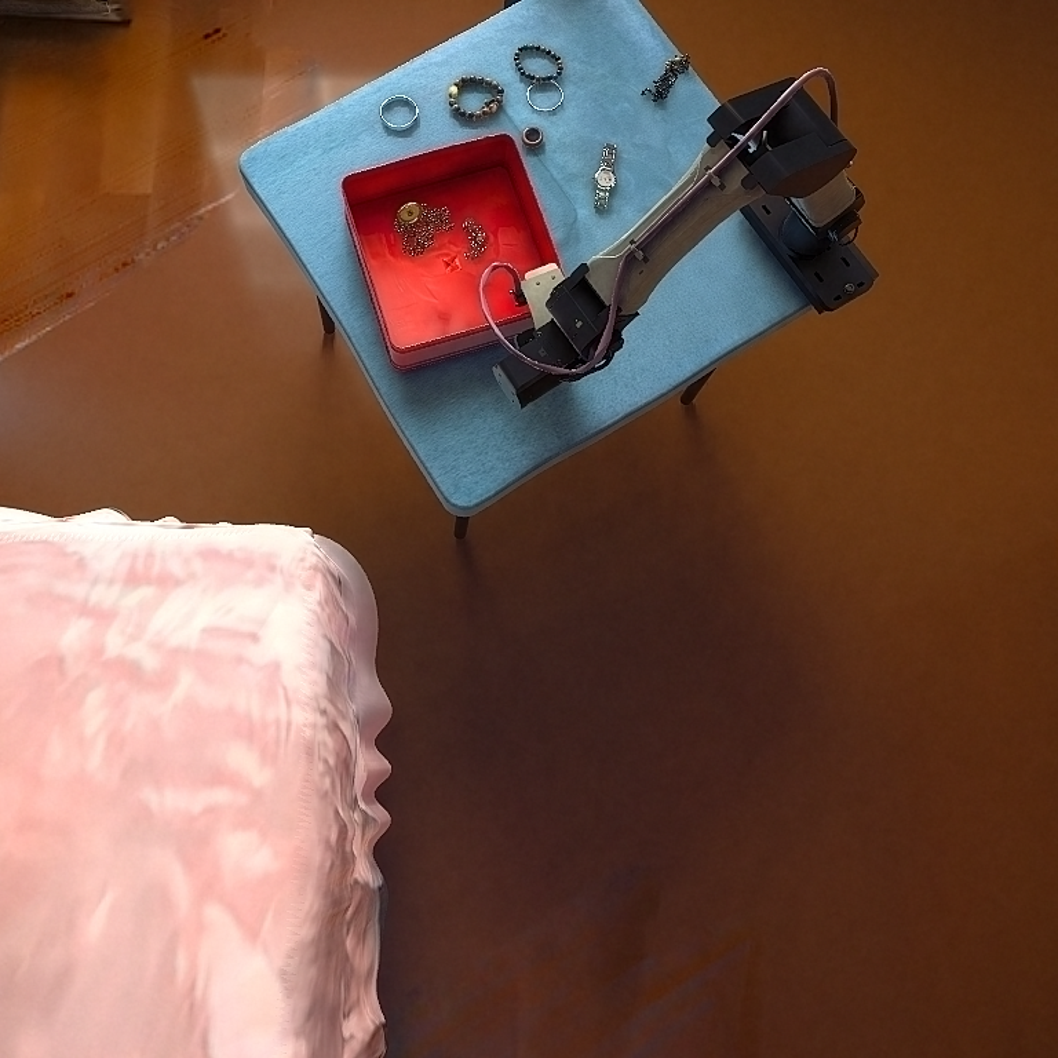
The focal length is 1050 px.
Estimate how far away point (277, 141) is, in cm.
144.7
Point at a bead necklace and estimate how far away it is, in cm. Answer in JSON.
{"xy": [412, 210], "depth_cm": 139.7}
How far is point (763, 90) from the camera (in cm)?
96.0
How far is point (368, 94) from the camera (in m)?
1.460
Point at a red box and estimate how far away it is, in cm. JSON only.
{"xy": [438, 294], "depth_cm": 138.1}
